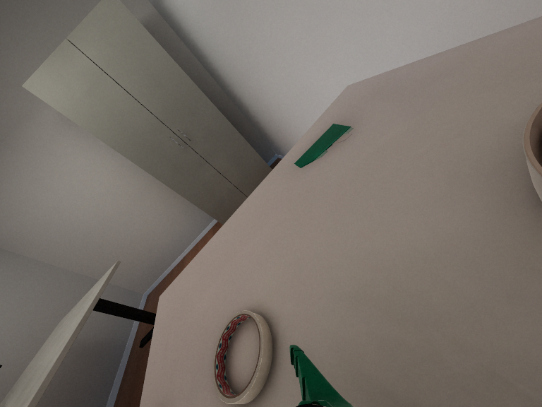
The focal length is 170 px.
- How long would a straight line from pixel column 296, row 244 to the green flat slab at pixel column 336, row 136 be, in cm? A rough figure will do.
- My estimate is 28 cm.
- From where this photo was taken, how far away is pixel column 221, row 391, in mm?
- The camera is 205 mm from pixel column 221, row 391.
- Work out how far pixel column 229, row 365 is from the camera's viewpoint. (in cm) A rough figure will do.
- Roughly 24 cm from the viewpoint.
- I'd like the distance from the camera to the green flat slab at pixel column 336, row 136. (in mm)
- Its depth is about 413 mm.
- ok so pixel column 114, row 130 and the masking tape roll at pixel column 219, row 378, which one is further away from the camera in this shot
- My answer is pixel column 114, row 130.
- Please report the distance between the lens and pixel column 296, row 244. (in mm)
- Close to 294 mm.
